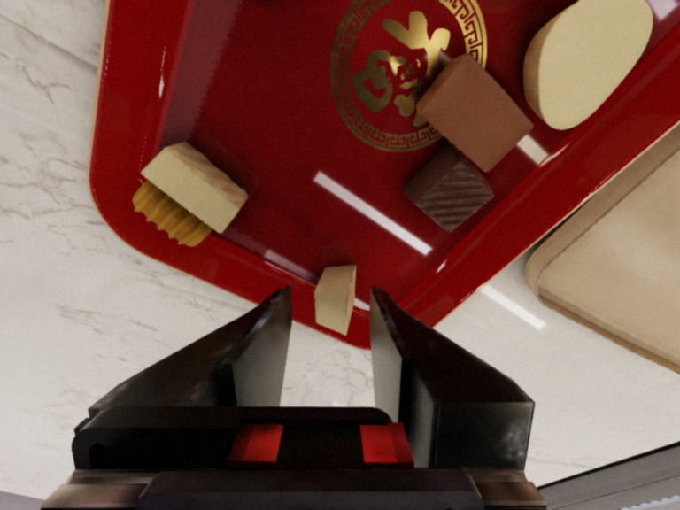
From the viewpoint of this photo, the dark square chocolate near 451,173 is 10.7 centimeters away.
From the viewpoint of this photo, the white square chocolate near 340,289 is 13.2 centimeters away.
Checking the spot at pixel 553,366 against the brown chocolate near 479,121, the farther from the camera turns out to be the spot at pixel 553,366.
